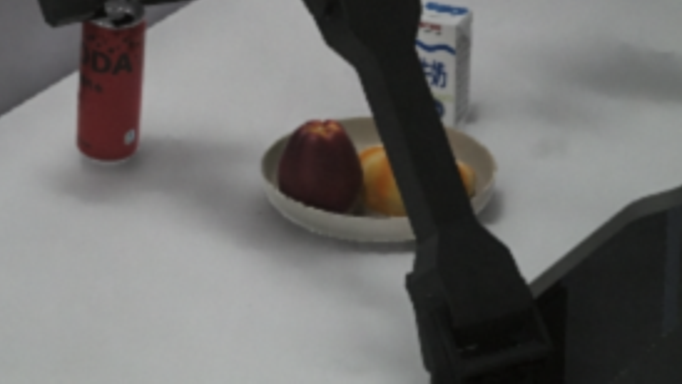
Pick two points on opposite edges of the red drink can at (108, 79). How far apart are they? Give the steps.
True size ~ 5.7 cm
Endpoints: (80, 78), (144, 81)
Apparent size = sqrt((144 - 80)**2 + (81 - 78)**2) = 64 px
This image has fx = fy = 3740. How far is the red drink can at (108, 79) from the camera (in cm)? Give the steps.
Depth = focal length * true size / apparent size = 3740 * 5.7 / 64 = 333.1 cm
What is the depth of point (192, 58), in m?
3.573
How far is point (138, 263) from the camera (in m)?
3.183
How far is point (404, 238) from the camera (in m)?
3.199
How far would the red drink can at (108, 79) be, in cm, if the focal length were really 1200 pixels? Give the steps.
Depth = focal length * true size / apparent size = 1200 * 5.7 / 64 = 106.9 cm
